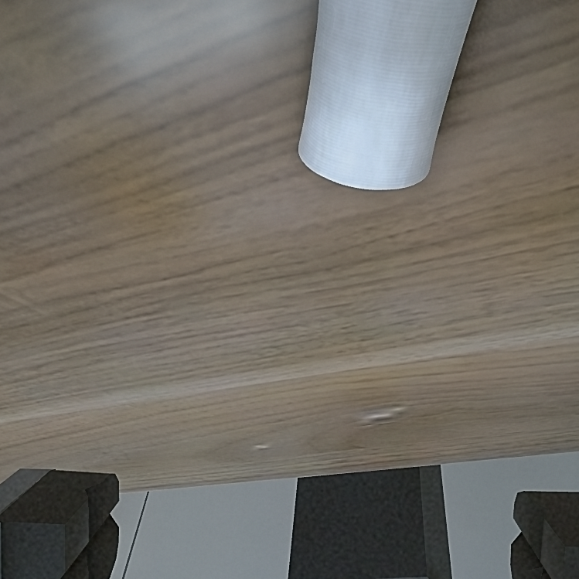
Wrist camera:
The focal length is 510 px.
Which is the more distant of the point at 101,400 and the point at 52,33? The point at 101,400
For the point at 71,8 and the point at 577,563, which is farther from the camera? The point at 71,8
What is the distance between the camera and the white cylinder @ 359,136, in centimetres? 12.2 centimetres
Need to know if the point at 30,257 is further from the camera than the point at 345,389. No
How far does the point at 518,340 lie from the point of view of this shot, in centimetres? 21.3 centimetres
